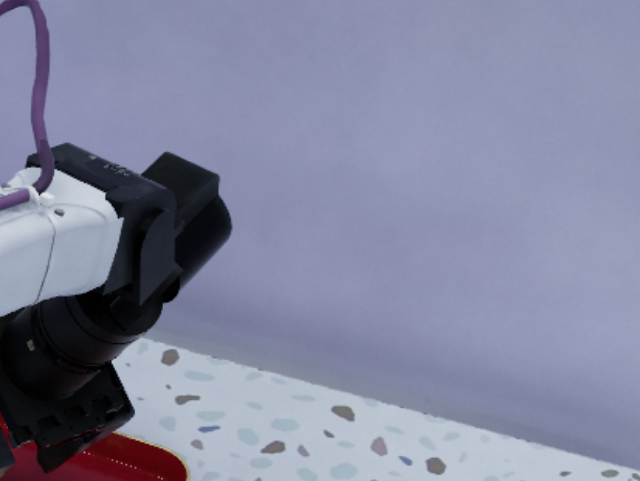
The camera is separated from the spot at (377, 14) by 5.9 ft.
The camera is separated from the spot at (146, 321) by 5.2 ft.
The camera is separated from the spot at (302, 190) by 6.2 ft.
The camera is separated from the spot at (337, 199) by 6.2 ft.
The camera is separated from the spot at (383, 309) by 6.3 ft.
